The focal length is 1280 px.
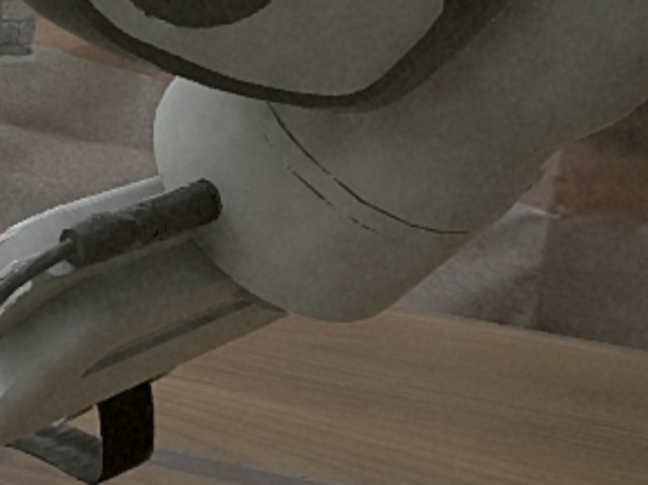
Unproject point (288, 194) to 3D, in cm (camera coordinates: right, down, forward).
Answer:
(-0.9, -1.1, 30.9)

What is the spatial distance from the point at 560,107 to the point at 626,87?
0.01 m

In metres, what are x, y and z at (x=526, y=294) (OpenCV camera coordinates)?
(0.136, 0.036, 0.885)

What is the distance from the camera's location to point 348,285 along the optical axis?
0.33 meters

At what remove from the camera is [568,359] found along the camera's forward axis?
33.50 inches

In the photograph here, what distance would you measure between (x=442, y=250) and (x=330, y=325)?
541mm

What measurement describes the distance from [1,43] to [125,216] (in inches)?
27.45

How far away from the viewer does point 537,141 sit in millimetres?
295

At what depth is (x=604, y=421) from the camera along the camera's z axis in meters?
0.78

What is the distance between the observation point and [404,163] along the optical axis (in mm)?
298

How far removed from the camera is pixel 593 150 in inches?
32.94

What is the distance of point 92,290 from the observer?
30.3cm

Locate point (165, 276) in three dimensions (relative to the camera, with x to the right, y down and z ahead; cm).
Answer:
(-4.0, 0.9, 31.9)

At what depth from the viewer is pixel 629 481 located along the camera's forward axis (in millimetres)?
712

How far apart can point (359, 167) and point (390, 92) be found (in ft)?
0.13

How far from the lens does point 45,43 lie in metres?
0.94
